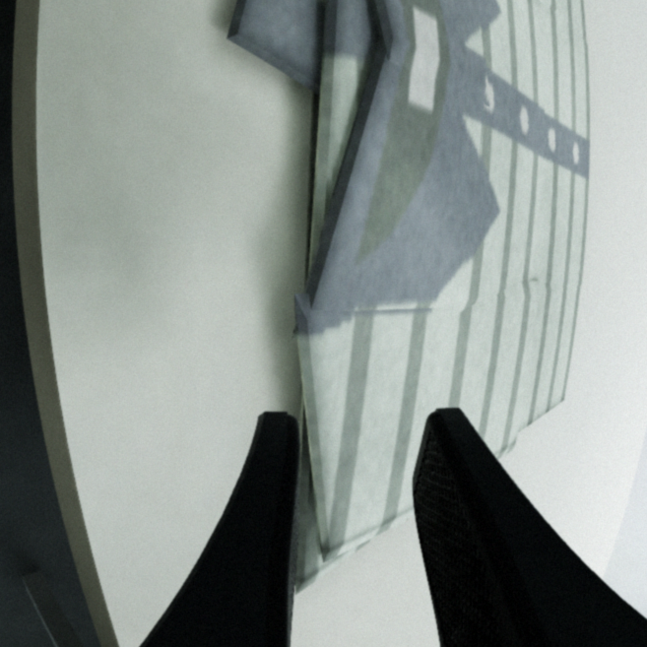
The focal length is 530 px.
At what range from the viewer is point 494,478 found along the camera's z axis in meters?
0.073

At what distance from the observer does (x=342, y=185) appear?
119 mm

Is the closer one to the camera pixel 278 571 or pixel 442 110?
pixel 278 571

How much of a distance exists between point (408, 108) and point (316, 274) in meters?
0.051

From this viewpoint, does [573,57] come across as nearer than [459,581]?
No

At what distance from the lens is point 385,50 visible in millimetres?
118

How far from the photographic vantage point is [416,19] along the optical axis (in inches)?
4.81

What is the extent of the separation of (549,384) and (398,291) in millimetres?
153

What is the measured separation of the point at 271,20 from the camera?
10.5cm

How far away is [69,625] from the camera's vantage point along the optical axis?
0.691 metres

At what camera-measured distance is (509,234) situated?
188 mm

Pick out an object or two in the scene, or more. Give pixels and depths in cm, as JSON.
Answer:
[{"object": "shirt", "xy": [472, 194], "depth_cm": 15.9}]

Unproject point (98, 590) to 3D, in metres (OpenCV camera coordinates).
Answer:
(-0.055, 0.066, 0.111)

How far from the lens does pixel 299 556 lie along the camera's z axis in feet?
0.462

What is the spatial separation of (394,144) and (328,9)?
0.038 meters

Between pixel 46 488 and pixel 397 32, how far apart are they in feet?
3.057

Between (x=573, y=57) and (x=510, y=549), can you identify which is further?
(x=573, y=57)

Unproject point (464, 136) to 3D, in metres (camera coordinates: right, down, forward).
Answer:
(0.043, -0.056, 0.149)
